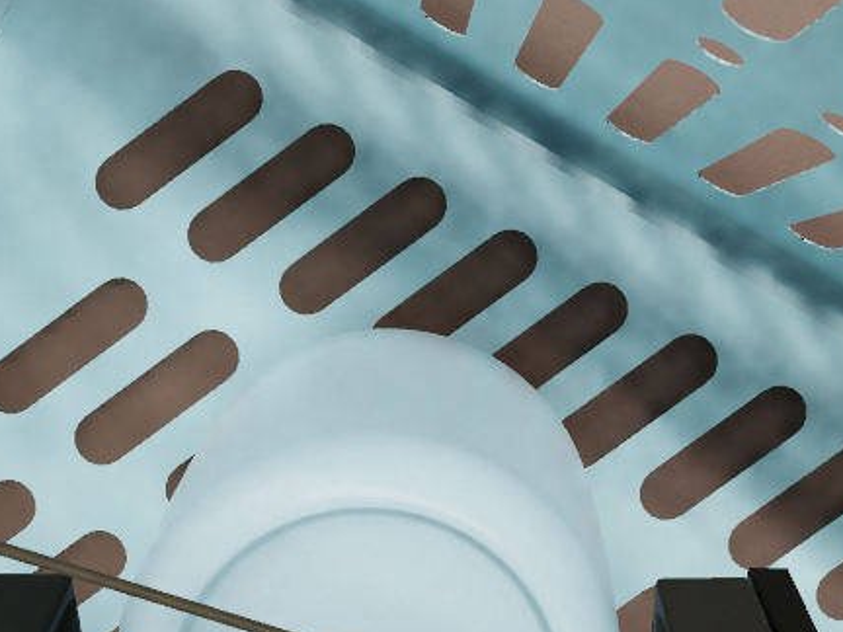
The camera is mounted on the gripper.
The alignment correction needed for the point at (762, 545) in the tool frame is 2.6 in to the right and 1.1 in down.
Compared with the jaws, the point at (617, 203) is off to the right.
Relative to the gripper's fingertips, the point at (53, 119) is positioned 2.2 in to the left, 1.7 in up and 3.0 in forward.
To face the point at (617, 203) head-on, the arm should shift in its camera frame up.
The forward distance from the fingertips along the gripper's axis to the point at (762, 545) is 2.1 in.
